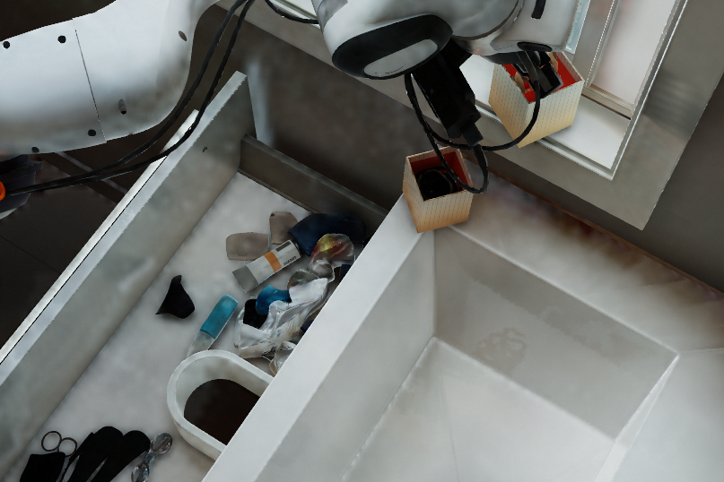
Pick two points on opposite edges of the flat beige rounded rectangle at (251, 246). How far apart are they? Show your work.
Actual span ≈ 6.3 cm
Edge pixels: (226, 246), (268, 246)
Span in pixels = 268 - 226 = 42 px
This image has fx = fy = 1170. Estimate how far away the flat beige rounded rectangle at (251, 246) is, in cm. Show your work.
Distance = focal length × actual span / span in pixels = 1170 × 6.3 / 42 = 175.5 cm
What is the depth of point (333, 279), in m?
1.665
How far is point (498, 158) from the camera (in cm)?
143.6
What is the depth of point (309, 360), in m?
1.353
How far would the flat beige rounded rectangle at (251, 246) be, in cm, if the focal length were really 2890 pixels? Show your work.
Distance = focal length × actual span / span in pixels = 2890 × 6.3 / 42 = 433.5 cm
